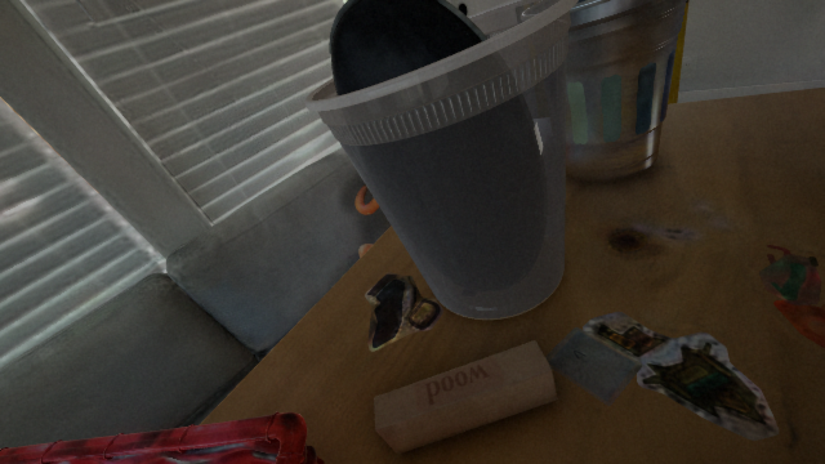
To grasp the wooden block, what opening width is needed (cm)? Answer: 2.8 cm
Can u tell how long the wooden block is
(Unit: cm) Answer: 7.5 cm
how far away is the clear plastic tub seen at (503, 161) from the camera in this shot
(Unit: cm) Answer: 11.9 cm
dist the wooden block seen at (516, 391) to the clear plastic tub seen at (503, 161) (cm)? Answer: 9.2 cm
